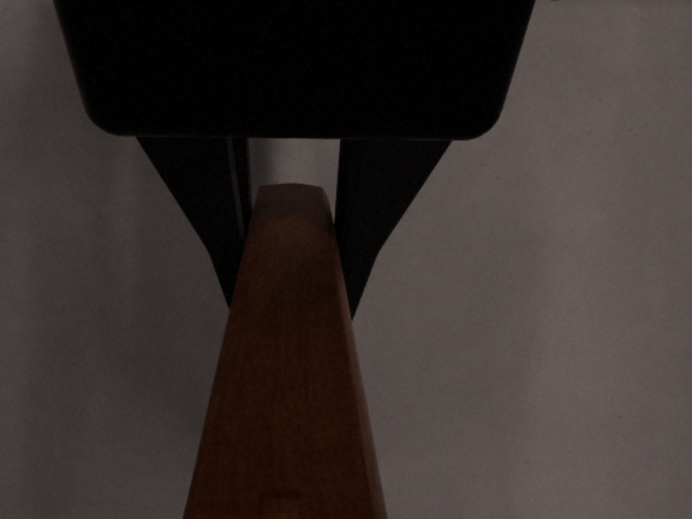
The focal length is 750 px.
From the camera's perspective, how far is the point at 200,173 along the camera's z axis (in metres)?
0.152

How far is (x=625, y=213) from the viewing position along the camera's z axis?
0.959 ft

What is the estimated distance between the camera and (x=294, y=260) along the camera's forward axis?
0.152 metres

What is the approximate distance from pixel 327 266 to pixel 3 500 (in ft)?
0.648

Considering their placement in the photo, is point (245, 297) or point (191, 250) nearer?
point (245, 297)

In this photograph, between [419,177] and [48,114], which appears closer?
[419,177]

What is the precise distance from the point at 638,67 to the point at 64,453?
0.258 metres

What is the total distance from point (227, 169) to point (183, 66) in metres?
0.086

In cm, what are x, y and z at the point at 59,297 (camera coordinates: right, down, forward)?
(-10.5, 1.4, 27.0)

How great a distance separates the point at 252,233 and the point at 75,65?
4.09 inches

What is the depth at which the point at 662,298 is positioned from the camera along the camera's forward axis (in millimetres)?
298

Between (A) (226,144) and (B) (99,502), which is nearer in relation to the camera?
(A) (226,144)

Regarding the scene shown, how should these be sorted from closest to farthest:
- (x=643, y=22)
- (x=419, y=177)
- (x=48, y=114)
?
(x=419, y=177) < (x=48, y=114) < (x=643, y=22)

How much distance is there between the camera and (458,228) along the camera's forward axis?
28.5cm

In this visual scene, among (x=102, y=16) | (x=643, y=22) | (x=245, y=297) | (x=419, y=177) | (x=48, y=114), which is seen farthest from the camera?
(x=643, y=22)

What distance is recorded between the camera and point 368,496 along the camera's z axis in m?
0.079

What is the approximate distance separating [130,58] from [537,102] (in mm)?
239

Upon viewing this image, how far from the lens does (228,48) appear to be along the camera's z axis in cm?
6.5

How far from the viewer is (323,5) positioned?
0.062 meters

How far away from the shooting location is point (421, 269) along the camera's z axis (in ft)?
0.935

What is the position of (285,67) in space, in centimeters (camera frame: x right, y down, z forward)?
(-0.5, -1.7, 6.7)

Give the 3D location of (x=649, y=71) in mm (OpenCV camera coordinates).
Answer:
(113, -70, 287)

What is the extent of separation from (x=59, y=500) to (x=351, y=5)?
0.266 meters
